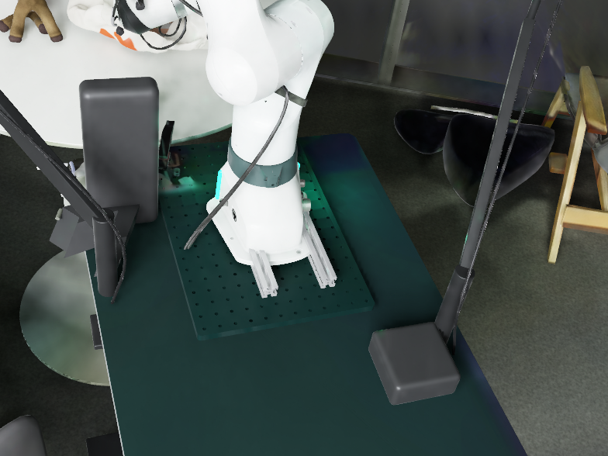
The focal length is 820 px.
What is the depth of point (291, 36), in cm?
123.2
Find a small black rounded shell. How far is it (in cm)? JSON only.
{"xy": [432, 128], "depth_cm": 352.3}
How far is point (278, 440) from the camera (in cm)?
119.9
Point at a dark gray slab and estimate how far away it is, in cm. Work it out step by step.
Position in the image: (133, 169)
Edges: (82, 150), (158, 150)
Span in pixels = 158 − 82 = 76 px
Real span ≈ 11.8 cm
Distance = focal length × real span ÷ span in pixels = 820 × 11.8 ÷ 76 = 127.3 cm
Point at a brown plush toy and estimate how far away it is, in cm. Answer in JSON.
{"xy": [35, 3], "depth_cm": 179.2}
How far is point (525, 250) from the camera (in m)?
3.15
